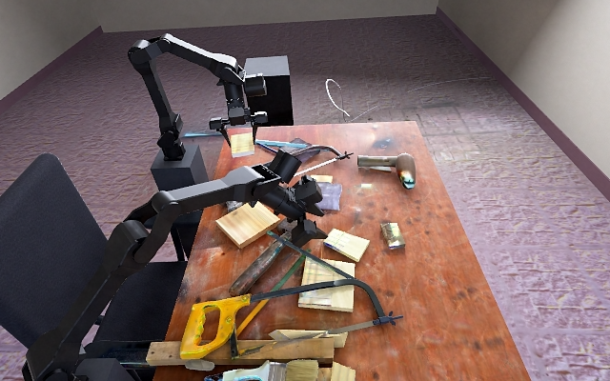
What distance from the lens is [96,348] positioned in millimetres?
970

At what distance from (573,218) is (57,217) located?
2.50m

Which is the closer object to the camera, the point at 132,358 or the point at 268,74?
the point at 132,358

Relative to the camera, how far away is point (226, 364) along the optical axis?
74.3 cm

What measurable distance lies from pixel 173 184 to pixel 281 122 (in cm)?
113.8

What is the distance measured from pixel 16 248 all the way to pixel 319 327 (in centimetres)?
79.4

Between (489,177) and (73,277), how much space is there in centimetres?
235.6

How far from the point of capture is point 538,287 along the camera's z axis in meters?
1.79

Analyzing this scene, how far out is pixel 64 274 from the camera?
1.11 metres

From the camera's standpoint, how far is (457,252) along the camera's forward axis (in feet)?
3.04

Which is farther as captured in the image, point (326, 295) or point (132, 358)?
point (132, 358)

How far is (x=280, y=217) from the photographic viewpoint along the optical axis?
105.7cm

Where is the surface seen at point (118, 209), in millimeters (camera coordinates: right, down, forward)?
(-1213, 121, 2391)

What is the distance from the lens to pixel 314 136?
4.495 ft

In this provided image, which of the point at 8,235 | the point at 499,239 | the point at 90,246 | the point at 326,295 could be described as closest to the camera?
the point at 326,295

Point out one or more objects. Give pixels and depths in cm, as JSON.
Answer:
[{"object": "grey metal hacksaw", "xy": [342, 156], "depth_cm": 122.3}, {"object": "yellow handled hacksaw", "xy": [228, 312], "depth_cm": 78.3}, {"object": "brown wood strip", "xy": [322, 350], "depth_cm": 73.3}, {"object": "brown hammer", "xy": [234, 290], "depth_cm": 83.4}, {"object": "square pale wood board", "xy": [238, 229], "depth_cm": 100.4}]

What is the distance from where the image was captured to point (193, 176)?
51.52 inches

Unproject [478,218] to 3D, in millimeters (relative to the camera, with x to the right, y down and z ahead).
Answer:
(1022, 165, 2159)
